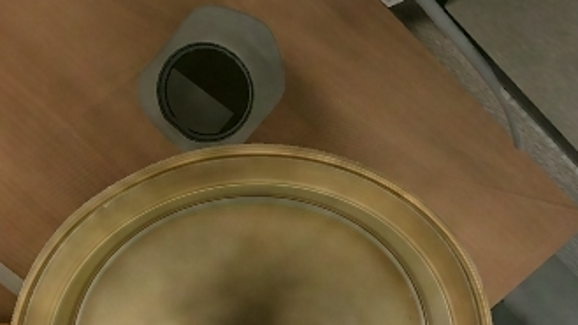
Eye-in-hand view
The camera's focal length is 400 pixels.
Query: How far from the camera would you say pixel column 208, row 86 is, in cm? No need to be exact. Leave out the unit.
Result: 36
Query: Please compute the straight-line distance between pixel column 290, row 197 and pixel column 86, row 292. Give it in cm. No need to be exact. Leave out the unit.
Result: 8
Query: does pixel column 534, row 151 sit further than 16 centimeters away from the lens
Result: Yes.
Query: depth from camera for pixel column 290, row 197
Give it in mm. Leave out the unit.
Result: 132
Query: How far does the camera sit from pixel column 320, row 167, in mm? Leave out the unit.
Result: 125
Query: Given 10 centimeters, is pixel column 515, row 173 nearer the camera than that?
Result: No.
